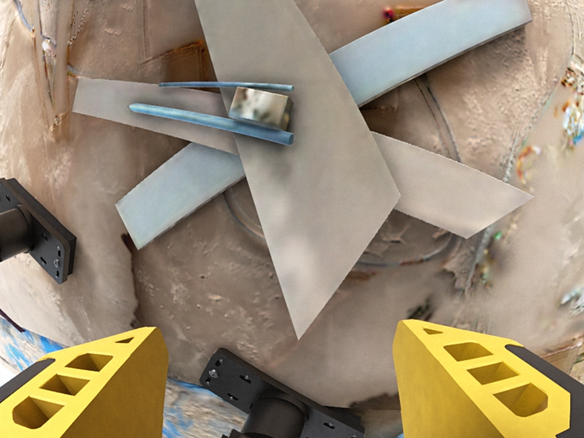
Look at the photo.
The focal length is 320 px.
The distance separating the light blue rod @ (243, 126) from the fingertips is 0.14 m.
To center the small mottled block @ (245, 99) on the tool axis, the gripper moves 0.02 m to the left and 0.06 m up.
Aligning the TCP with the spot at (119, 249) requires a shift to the left.
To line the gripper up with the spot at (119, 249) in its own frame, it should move 0.19 m to the left and 0.10 m down.
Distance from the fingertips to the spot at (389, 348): 0.23 m.
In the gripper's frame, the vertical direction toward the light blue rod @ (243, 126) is up.
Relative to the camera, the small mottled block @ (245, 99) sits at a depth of 0.17 m.
